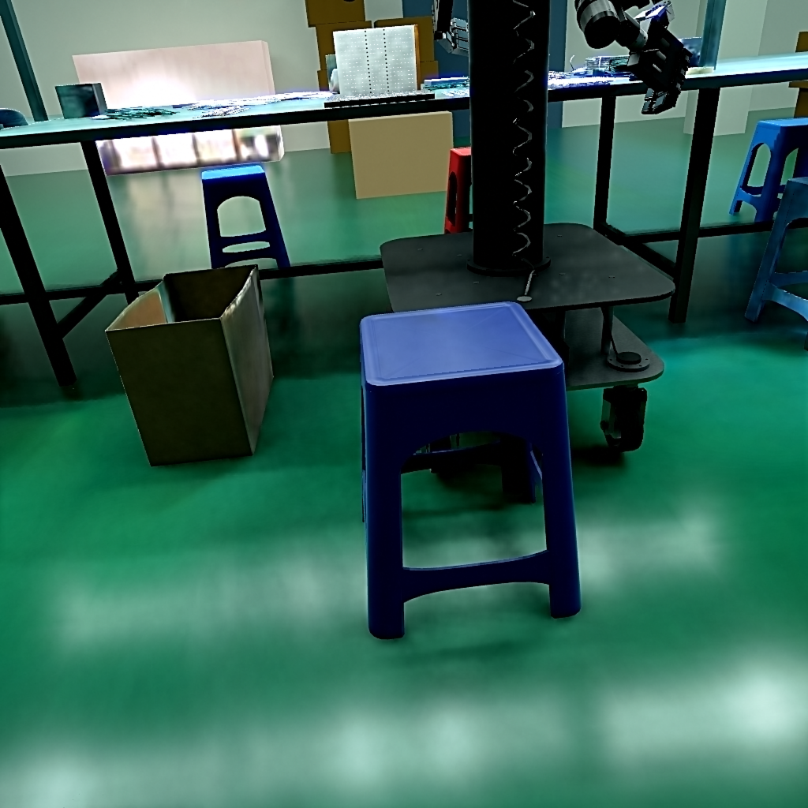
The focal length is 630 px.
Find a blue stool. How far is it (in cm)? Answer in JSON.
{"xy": [454, 366], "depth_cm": 90.2}
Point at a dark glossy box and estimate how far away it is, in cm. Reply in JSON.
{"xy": [84, 95], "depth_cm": 207.8}
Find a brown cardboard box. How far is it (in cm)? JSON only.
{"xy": [218, 398], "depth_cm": 147.9}
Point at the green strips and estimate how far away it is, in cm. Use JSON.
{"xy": [140, 114], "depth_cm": 184.0}
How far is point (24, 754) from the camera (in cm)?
90.2
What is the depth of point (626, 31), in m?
1.289
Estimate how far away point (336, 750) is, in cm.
87.3
